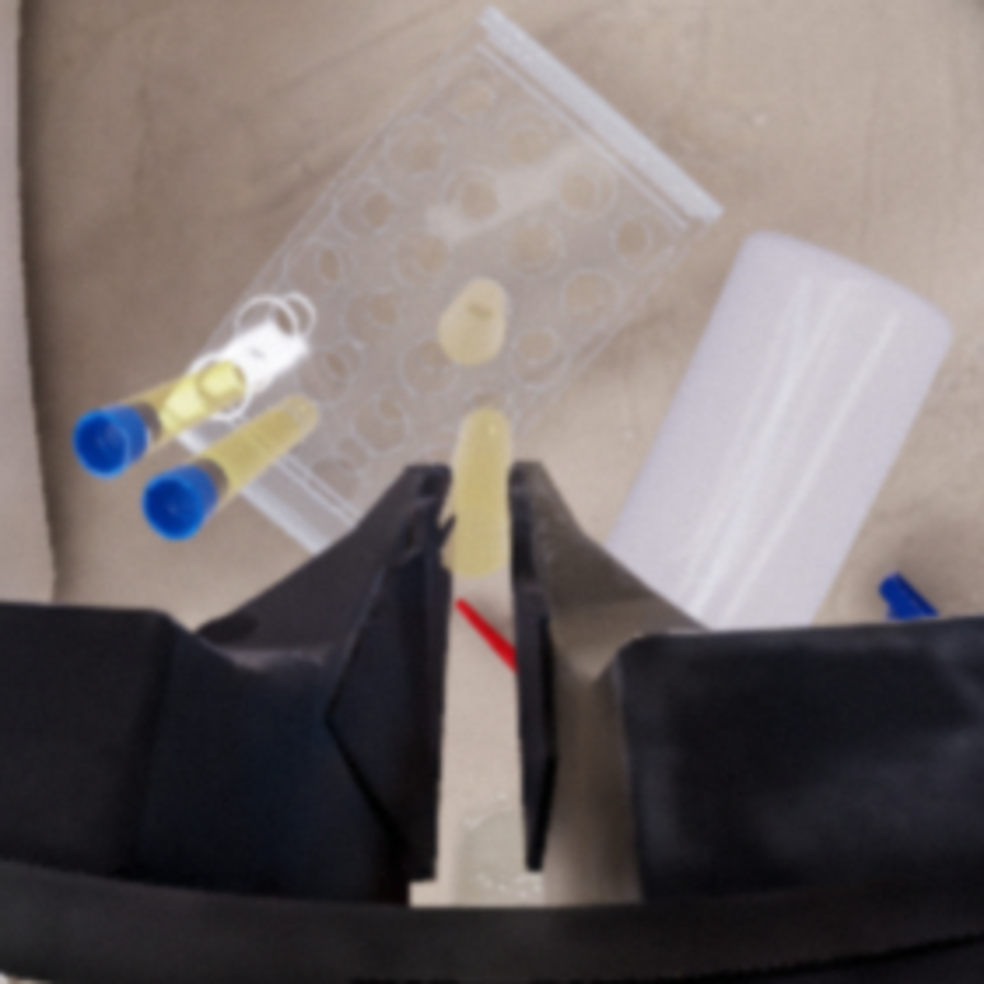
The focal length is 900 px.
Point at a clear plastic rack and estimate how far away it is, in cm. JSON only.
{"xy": [484, 243], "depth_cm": 20.5}
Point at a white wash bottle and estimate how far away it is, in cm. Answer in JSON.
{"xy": [754, 400], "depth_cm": 19.7}
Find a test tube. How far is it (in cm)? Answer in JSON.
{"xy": [484, 474], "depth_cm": 14.9}
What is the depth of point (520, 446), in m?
0.250
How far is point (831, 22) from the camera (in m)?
0.227
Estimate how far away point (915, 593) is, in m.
0.264
